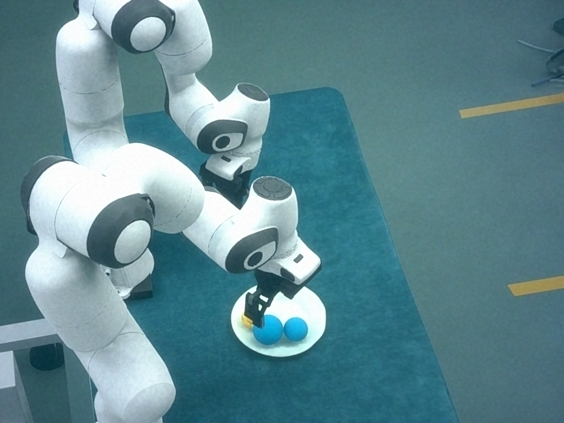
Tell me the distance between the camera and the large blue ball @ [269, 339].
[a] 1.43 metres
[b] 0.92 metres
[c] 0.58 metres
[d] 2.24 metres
d

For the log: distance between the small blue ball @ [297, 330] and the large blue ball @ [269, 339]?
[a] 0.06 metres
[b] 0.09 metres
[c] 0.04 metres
a

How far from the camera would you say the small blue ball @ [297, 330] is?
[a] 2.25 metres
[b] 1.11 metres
a

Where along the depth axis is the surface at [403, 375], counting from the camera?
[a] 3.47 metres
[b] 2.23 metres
b

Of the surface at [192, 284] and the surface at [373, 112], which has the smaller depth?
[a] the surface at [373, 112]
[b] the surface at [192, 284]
b

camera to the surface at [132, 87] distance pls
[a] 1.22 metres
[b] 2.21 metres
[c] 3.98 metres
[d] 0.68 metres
c

